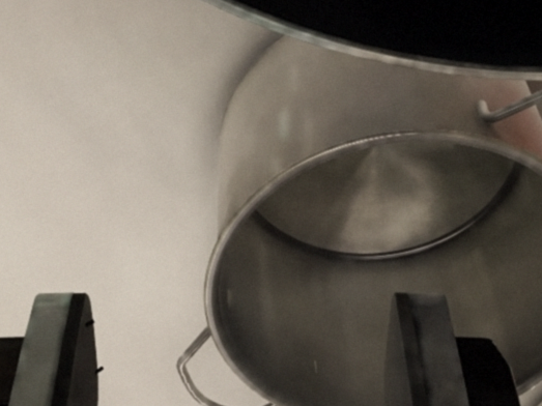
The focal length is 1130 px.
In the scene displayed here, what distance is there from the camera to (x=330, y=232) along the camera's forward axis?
0.344m

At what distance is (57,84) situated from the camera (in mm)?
311

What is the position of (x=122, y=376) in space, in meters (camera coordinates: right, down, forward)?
(-0.050, 0.058, 0.382)

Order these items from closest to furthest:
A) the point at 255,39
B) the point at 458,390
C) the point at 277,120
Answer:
the point at 458,390 → the point at 277,120 → the point at 255,39

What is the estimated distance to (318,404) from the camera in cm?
29.9

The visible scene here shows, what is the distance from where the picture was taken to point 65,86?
1.021 ft

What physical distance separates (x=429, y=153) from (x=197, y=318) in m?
0.095

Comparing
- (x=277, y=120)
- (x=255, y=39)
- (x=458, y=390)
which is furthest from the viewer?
(x=255, y=39)

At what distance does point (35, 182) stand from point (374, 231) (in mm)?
102

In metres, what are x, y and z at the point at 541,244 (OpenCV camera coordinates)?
(0.073, 0.011, 0.309)

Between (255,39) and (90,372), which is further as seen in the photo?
(255,39)

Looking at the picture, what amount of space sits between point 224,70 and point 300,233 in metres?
0.061

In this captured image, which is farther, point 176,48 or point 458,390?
point 176,48

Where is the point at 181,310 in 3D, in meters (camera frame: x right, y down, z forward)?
(-0.029, 0.034, 0.364)

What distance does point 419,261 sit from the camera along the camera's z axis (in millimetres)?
347

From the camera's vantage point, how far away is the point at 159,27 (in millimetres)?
301

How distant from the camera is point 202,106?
0.316m

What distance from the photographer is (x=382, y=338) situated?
0.325 meters

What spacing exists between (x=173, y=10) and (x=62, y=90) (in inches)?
1.57

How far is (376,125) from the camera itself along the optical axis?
252mm

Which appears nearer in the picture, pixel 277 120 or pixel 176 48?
pixel 277 120

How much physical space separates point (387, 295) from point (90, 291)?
0.094 m

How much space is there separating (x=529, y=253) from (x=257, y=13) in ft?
0.521
